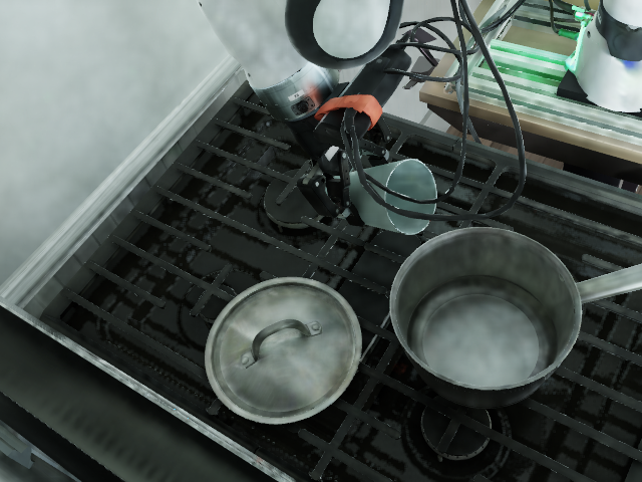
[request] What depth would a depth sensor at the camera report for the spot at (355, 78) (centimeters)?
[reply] 69.8 cm
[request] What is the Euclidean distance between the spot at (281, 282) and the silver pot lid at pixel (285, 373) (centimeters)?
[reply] 13.0 cm
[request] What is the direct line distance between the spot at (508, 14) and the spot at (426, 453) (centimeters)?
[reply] 74.5 cm
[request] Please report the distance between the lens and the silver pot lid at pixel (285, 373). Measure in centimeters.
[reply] 79.6 cm
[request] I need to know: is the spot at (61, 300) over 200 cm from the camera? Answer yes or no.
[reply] no
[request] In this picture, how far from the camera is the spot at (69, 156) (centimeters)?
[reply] 97.3 cm
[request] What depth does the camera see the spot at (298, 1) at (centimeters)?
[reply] 56.4 cm
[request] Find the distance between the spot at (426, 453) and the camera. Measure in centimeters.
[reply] 78.8 cm
